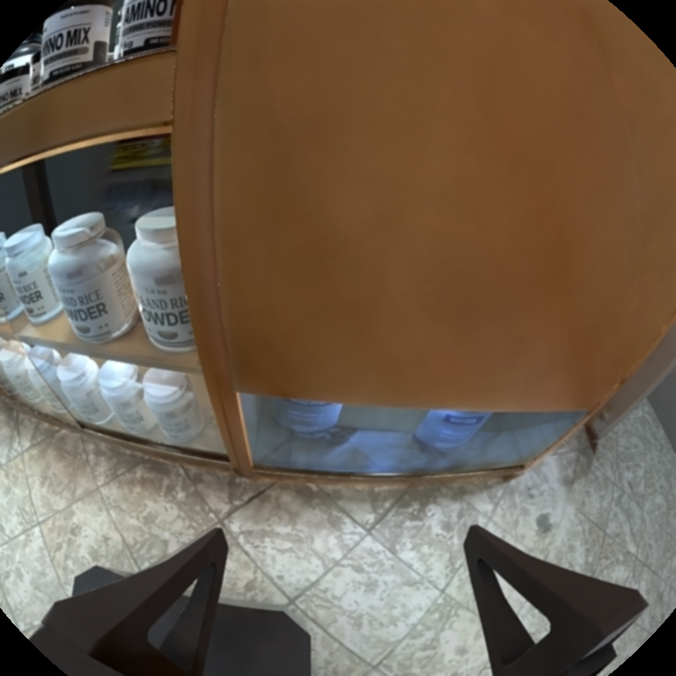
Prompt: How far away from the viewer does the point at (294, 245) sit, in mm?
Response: 330 mm

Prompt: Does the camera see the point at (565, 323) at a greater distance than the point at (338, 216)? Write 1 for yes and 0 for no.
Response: 1

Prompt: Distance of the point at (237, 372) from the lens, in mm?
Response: 483 mm

